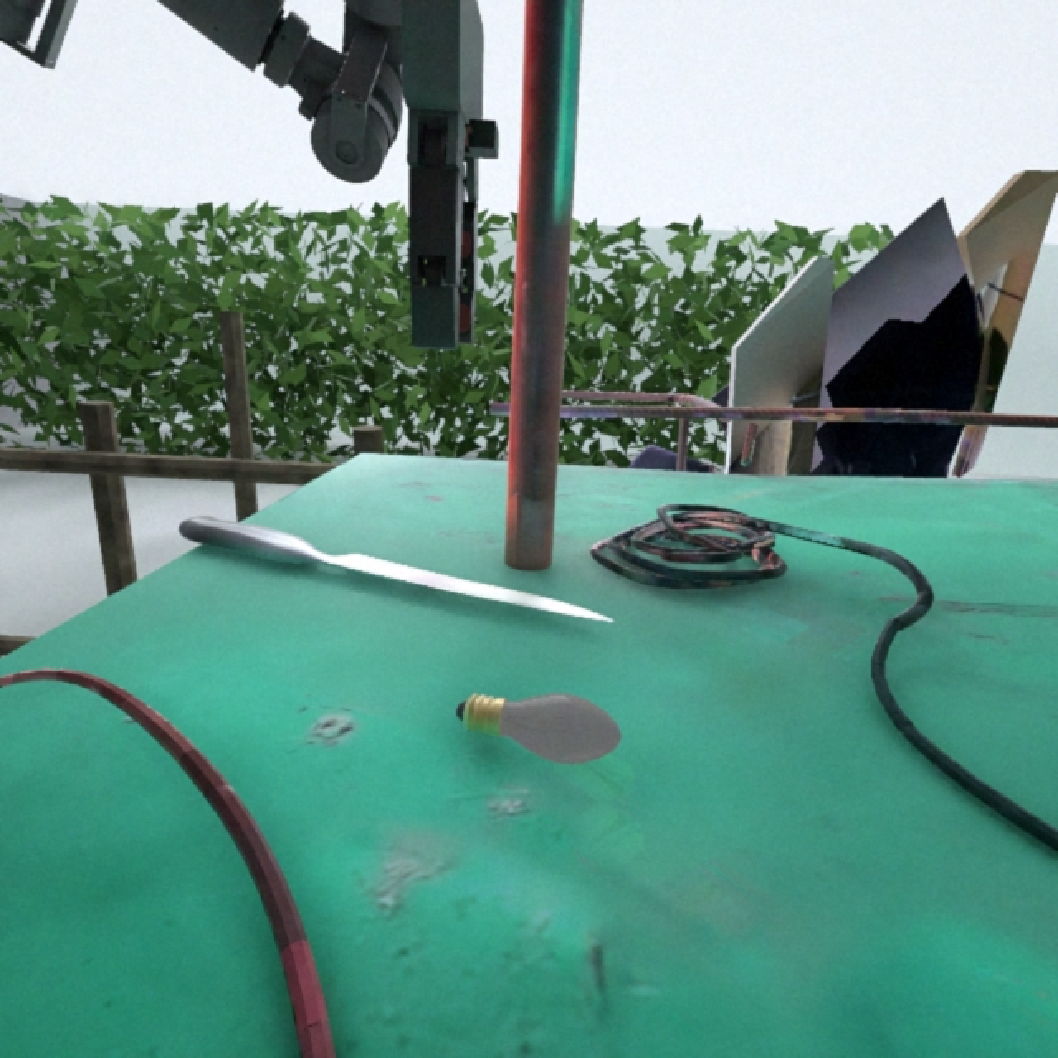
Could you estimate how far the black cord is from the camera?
roughly 208 millimeters
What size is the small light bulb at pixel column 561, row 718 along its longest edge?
roughly 47 millimeters
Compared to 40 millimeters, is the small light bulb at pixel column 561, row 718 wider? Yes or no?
no
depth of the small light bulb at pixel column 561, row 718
roughly 185 millimeters
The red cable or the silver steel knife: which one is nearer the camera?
the red cable
